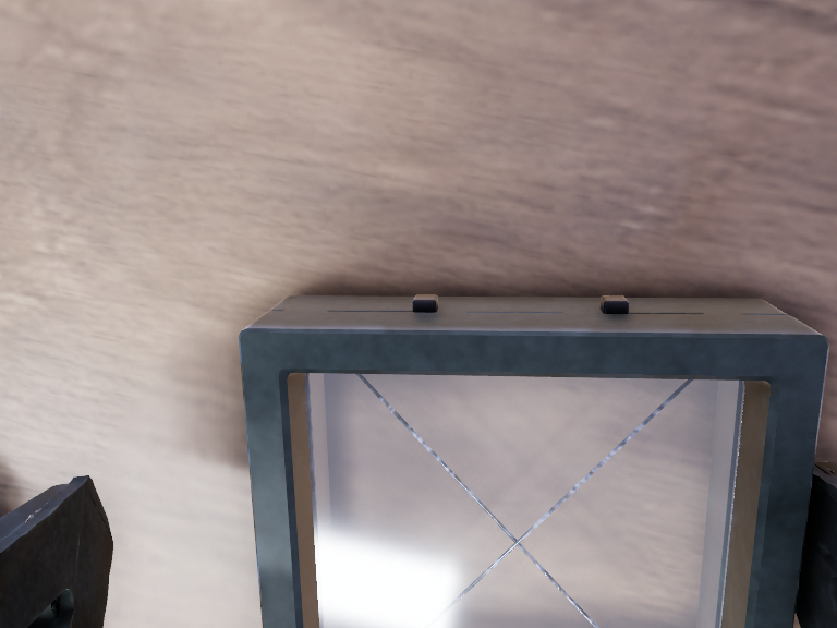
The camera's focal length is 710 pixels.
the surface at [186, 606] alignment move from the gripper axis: 43 mm to the left, 33 mm down
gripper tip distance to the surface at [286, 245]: 44 mm
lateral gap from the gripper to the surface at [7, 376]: 71 mm to the left
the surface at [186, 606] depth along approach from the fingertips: 9 mm
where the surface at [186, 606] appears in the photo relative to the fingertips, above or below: below
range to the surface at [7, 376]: 116 mm
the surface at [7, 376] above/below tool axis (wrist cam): 6 mm up
